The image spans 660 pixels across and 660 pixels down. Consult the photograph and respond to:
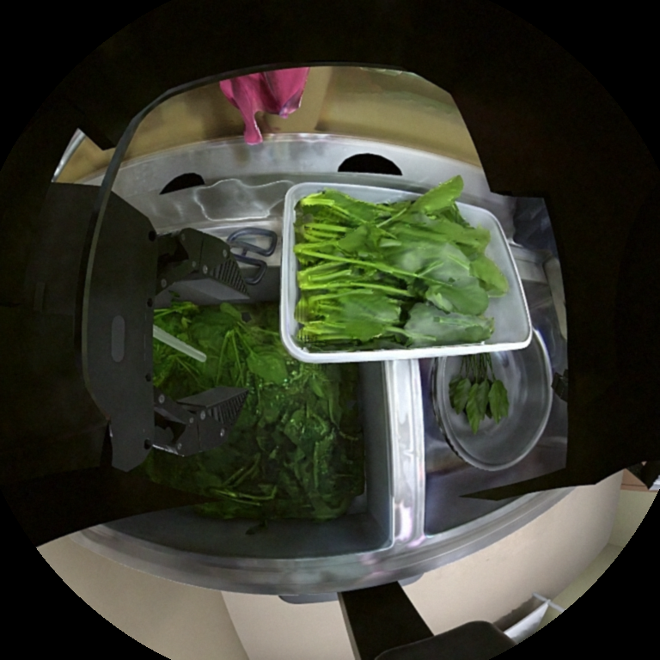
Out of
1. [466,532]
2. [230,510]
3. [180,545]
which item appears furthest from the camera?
[230,510]

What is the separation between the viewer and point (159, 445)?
89 mm

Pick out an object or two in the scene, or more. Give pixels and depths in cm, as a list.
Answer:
- black handled scissors (250,281): 32.0 cm
- sink basin (314,538): 29.4 cm
- spinach plant (481,400): 50.8 cm

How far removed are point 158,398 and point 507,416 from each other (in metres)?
0.708

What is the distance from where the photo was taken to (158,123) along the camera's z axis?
0.178 m

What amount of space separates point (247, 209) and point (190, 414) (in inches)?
11.93

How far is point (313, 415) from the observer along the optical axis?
1.335ft

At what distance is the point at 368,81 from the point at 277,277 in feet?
0.965

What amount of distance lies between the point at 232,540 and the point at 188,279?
0.383 meters

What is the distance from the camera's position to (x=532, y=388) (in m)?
0.506

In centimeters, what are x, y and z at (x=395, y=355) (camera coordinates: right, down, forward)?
(6.0, 2.3, 22.4)

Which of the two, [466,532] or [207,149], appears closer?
[207,149]

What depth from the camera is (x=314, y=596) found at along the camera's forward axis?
54.9cm

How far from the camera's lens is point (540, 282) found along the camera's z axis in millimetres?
407

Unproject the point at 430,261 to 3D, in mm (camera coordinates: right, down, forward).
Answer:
(107, -72, 246)

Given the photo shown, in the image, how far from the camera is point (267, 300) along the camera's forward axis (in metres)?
0.453

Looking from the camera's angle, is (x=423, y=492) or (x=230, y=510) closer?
(x=423, y=492)

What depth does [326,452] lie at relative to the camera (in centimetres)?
38.7
